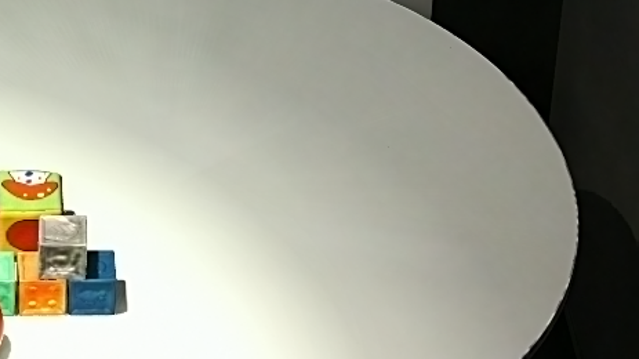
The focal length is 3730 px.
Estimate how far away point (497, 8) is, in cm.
528.5
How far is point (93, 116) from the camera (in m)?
4.639
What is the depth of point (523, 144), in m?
4.619
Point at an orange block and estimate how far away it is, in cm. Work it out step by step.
Location: (33, 290)
Edges: (16, 283), (66, 283)
Size in the image = 66 − 16 = 50 px
Real size ≈ 5.7 cm
Depth = focal length × real size / size in the image = 3730 × 5.7 / 50 = 425.2 cm
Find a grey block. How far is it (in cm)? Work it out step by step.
Location: (60, 245)
Edges: (62, 215), (62, 280)
Size in the image = 280 − 215 = 65 px
Real size ≈ 7.5 cm
Depth = focal length × real size / size in the image = 3730 × 7.5 / 65 = 430.4 cm
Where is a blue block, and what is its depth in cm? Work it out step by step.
Location: (83, 303)
Edges: (91, 250), (91, 314)
Size in the image = 314 − 250 = 64 px
Real size ≈ 7.4 cm
Depth = focal length × real size / size in the image = 3730 × 7.4 / 64 = 431.3 cm
